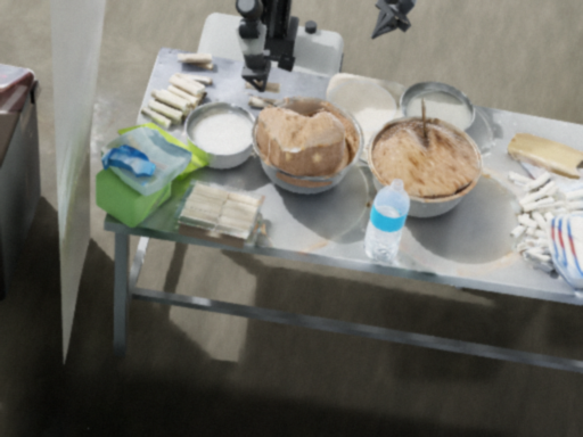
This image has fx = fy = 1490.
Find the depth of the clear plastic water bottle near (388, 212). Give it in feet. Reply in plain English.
Estimated at 12.1 ft.
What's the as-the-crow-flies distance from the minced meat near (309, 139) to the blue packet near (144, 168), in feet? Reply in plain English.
Around 1.4 ft, point to point.
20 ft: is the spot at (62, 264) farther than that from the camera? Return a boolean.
False
